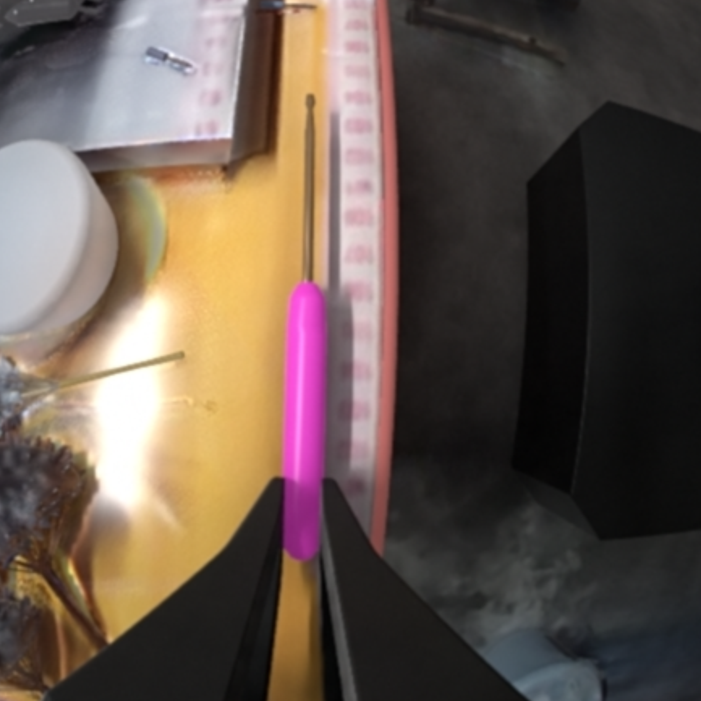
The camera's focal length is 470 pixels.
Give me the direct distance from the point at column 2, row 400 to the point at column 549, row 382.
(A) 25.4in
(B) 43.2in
A
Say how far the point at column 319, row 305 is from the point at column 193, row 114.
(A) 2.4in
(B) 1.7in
A
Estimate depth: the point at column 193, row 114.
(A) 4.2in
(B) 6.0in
A
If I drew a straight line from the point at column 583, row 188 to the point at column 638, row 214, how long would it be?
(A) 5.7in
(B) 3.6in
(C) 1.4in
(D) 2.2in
B
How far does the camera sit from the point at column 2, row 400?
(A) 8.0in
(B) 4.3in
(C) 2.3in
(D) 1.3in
B
